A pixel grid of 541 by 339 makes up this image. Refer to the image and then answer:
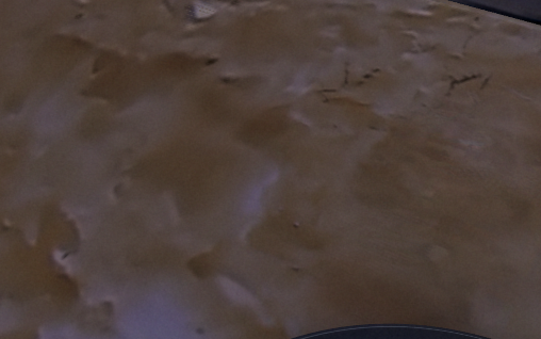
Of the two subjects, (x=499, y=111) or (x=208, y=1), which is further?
(x=208, y=1)

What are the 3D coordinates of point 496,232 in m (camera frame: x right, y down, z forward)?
(0.089, 0.025, 0.252)

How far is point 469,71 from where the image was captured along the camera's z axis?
1.083 feet

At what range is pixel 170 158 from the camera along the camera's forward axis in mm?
284

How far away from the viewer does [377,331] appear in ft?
0.639

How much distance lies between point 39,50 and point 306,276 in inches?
7.79

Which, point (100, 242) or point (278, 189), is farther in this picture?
point (278, 189)

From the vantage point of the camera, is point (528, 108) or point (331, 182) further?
point (528, 108)

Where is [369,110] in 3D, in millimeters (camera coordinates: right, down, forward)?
(47, -28, 308)

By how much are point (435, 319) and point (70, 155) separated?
0.549 feet

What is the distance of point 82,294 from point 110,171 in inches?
2.51

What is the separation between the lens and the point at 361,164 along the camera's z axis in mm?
281

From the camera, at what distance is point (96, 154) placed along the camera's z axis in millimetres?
287

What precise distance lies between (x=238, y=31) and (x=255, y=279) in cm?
16.7

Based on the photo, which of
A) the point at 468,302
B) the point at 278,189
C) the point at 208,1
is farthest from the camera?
the point at 208,1

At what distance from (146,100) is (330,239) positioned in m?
0.120

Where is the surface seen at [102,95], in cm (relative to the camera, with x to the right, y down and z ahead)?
(-8.0, -3.5, 31.7)

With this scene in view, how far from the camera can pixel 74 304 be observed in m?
0.230

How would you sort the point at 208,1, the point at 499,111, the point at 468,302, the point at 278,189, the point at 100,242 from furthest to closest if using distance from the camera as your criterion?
the point at 208,1, the point at 499,111, the point at 278,189, the point at 100,242, the point at 468,302

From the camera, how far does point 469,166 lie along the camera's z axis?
0.279 meters

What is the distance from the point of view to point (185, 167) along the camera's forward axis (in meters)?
0.280

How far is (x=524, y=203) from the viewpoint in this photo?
0.263 metres

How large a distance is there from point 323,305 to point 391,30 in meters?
0.186
